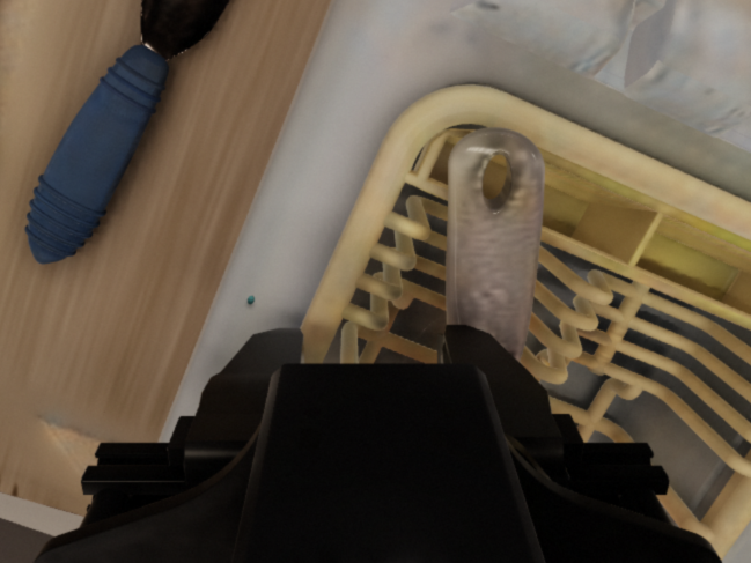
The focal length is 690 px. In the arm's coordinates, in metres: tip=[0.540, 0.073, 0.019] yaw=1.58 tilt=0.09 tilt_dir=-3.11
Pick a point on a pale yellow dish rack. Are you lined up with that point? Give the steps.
Pale yellow dish rack: at (639, 242)
Spot straight below the gripper: (366, 271)
Offset right in the image: about 0.063 m
Offset up in the image: about 0.027 m
Image right, in the arm's axes = (cos(yaw), sin(yaw)) = (cos(1.58), sin(1.58)) = (-0.009, 1.000)
Image up, in the arm's axes = (-sin(yaw), cos(yaw)) = (-1.000, -0.009)
Move = offset right * image right + offset up * image up = 0.063 * (-0.009, 1.000) + 0.027 * (-1.000, -0.009) = (-0.028, 0.063) m
Target = tip + move = (0.540, 0.073) + (-0.028, 0.063) = (0.512, 0.136) m
Distance to move = sqrt((-0.028)^2 + 0.063^2) = 0.069 m
Lined up (within 0.02 m)? 0.069 >= 0.02, so no
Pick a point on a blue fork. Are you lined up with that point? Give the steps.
Blue fork: at (194, 12)
Spot straight below the gripper: (366, 271)
Offset right in the image: about -0.057 m
Offset up in the image: about 0.082 m
Image right, in the arm's axes = (cos(yaw), sin(yaw)) = (cos(1.58), sin(1.58)) = (-0.009, 1.000)
Image up, in the arm's axes = (-sin(yaw), cos(yaw)) = (-1.000, -0.009)
Move = offset right * image right + offset up * image up = -0.057 * (-0.009, 1.000) + 0.082 * (-1.000, -0.009) = (-0.081, -0.058) m
Target = tip + move = (0.540, 0.073) + (-0.081, -0.058) = (0.459, 0.015) m
Distance to move = sqrt((-0.081)^2 + (-0.058)^2) = 0.100 m
Lined up (within 0.02 m)? 0.100 >= 0.02, so no
